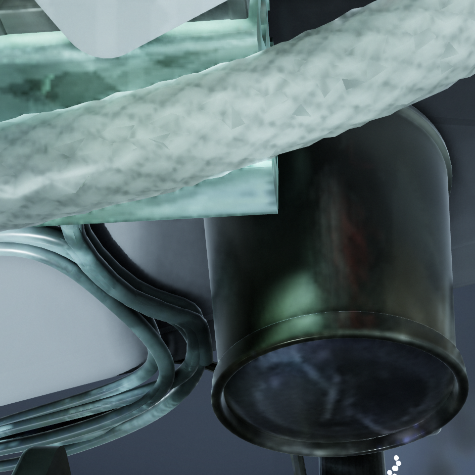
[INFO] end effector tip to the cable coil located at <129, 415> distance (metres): 0.148
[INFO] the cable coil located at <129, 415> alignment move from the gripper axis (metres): left 0.068 / down 0.085
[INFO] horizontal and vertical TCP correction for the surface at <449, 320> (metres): right 0.031 / up 0.016
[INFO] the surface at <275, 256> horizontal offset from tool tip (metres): left 0.006
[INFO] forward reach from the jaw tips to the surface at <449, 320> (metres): 0.019
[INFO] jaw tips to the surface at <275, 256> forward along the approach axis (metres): 0.023
